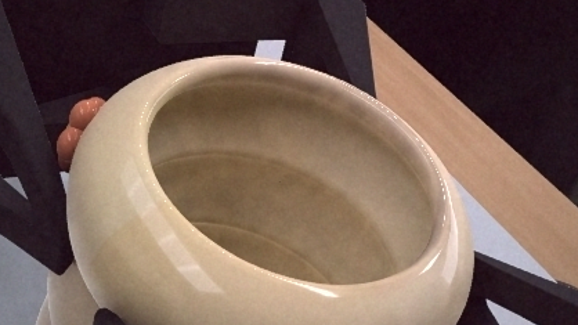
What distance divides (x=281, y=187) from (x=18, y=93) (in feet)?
0.290

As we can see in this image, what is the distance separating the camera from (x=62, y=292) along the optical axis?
0.713 ft

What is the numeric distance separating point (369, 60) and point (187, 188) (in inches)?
2.85

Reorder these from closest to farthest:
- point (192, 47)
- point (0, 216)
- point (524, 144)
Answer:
point (0, 216), point (192, 47), point (524, 144)

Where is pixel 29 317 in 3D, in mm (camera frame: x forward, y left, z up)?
(343, 99, -59)

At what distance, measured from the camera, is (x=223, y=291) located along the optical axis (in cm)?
18.3

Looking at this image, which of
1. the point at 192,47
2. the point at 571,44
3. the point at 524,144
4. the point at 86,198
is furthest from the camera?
the point at 524,144

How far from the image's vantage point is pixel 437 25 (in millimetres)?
1897

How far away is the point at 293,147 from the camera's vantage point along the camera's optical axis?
0.266 m

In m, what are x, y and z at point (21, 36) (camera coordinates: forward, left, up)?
(0.283, 0.085, 0.040)

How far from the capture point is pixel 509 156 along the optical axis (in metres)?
0.603

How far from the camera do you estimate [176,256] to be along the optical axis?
0.186 m

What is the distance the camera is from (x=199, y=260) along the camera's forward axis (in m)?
0.185

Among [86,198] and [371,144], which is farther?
[371,144]

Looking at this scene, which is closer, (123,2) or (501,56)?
(123,2)

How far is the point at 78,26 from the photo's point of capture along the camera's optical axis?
291mm

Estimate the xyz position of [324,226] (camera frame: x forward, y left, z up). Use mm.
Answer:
(281, -11, -20)

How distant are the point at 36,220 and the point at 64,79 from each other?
9.0 cm

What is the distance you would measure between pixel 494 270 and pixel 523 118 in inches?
67.95

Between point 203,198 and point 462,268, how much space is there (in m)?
0.098

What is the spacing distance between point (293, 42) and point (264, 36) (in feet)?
0.042

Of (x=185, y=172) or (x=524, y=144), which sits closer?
(x=185, y=172)

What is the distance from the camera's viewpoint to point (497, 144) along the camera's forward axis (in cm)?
61.3
